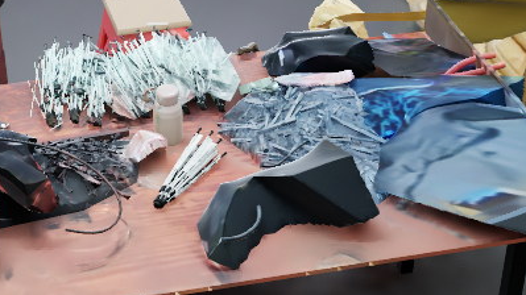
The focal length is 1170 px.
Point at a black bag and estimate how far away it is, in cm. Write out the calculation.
Location: (319, 196)
Edges: (199, 231), (359, 172)
Span in the image = √((359 - 199)² + (231 - 172)²) = 171 px
Physical span ≈ 37.0 cm
Depth = focal length · physical span / span in the image = 1170 · 37.0 / 171 = 253.2 cm
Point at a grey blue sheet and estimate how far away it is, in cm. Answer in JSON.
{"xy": [522, 179], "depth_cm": 257.3}
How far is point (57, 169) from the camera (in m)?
2.71
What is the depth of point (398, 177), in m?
2.66
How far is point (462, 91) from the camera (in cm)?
283.1
